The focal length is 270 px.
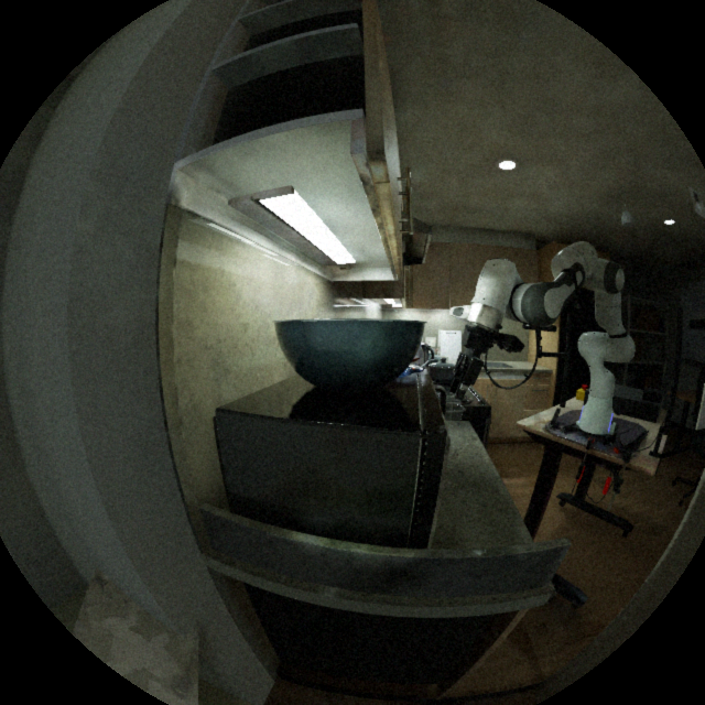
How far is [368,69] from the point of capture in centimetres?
21.3

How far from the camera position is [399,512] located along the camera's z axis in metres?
0.320

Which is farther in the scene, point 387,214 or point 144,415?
point 387,214

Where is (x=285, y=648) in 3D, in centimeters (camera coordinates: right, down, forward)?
(-20.4, 90.5, 46.5)

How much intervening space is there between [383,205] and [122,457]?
20.12 inches

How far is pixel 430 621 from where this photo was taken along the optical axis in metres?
0.354

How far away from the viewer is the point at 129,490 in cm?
24.6

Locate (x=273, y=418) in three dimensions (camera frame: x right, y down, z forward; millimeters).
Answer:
(-104, 86, 345)

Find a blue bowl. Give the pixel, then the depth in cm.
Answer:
(347, 340), 39.1 cm

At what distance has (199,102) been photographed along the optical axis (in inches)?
10.54

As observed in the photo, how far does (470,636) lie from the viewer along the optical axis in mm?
340

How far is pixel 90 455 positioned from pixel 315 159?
48.0cm

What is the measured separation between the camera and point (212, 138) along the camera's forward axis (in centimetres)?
32.7

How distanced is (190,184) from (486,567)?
71.0 centimetres

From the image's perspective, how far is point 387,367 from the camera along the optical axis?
431 millimetres

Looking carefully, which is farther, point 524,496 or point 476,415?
point 524,496

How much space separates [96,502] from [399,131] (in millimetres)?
1898

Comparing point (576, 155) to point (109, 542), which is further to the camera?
point (576, 155)
